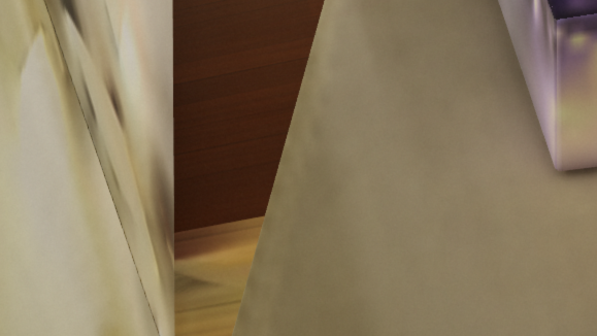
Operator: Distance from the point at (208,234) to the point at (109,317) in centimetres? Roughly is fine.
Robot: Approximately 40 cm.
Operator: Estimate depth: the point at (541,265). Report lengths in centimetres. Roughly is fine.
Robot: Approximately 31 cm.
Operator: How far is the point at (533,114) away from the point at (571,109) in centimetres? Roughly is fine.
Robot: Approximately 4 cm.
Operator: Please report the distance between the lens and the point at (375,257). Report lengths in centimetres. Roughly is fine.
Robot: Approximately 32 cm.
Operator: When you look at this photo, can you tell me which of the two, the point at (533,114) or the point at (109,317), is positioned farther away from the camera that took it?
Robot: The point at (109,317).
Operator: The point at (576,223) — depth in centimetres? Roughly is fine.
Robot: Approximately 32 cm.
